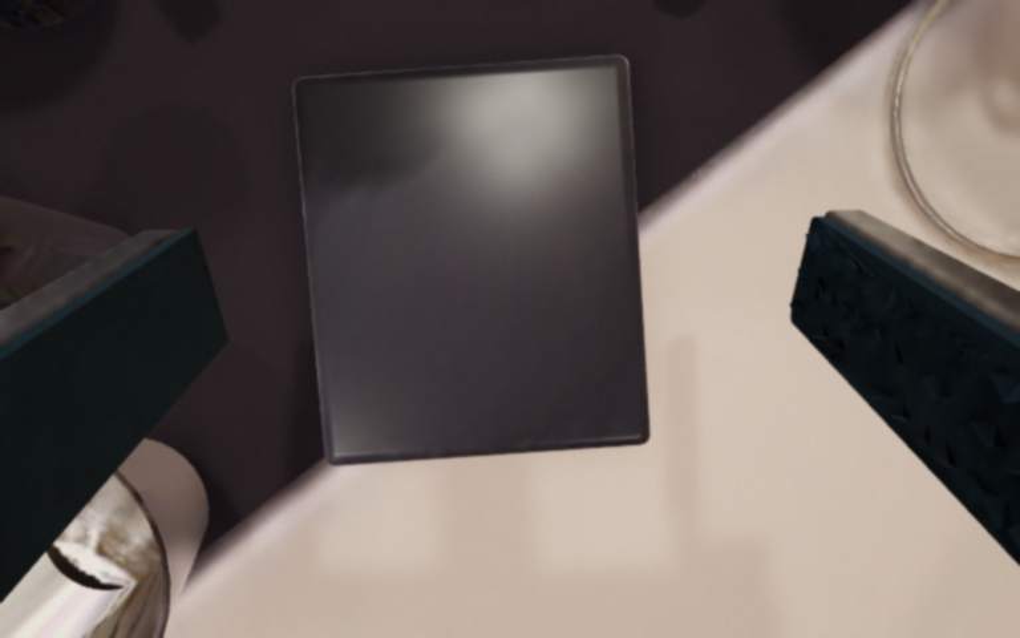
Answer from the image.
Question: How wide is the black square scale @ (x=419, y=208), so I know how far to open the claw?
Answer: 8.5 cm.

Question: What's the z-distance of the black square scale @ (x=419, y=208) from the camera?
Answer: 14.9 cm.

